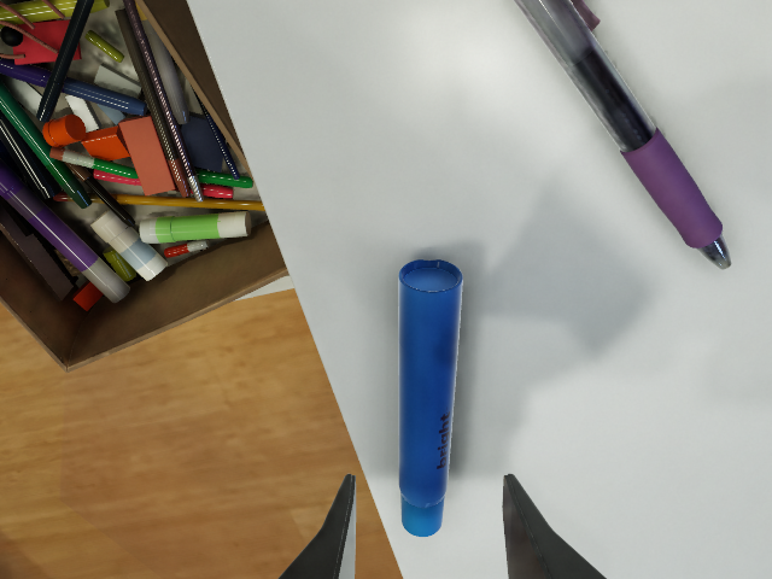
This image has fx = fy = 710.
Can you tell me which is farther away, the green writing implement located at column 65, row 155 or the blue cylinder located at column 422, row 379? Answer: The green writing implement
Work out whether the brown writing implement located at column 176, row 171 or the purple pen located at column 651, row 163 is the more distant one. Answer: The brown writing implement
Could you figure out which of the yellow pencil located at column 249, row 203 and the yellow highlighter located at column 28, row 9 is farther away? Answer: The yellow pencil
